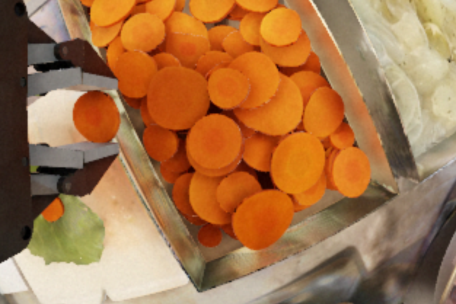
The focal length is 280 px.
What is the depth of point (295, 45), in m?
0.195
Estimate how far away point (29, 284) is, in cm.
24.0
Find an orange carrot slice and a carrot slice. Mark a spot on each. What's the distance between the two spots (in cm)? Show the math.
Orange carrot slice: at (217, 141), depth ≈ 19.1 cm
Carrot slice: at (98, 121), depth ≈ 15.7 cm
Offset across the image ≈ 7.2 cm
Depth offset = 19.1 - 15.7 = 3.4 cm
Total distance = √(offset across the image² + depth offset²) = √(7.2² + 3.4²) = 8.0 cm
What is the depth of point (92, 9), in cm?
20.4
